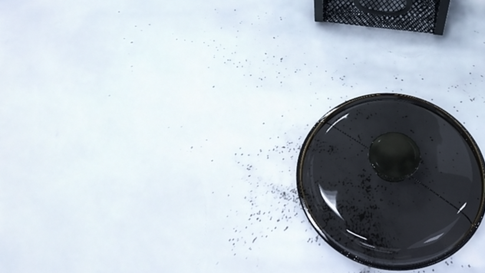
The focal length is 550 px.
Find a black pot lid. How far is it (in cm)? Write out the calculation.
Position in the image: (431, 183)
Edges: (392, 93), (392, 270)
Size in the image = 270 - 93 = 177 px
True size ≈ 11.6 cm
Depth = focal length * true size / size in the image = 550 * 11.6 / 177 = 36.0 cm
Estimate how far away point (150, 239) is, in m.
0.348
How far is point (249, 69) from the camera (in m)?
0.417
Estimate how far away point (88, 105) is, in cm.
40.8
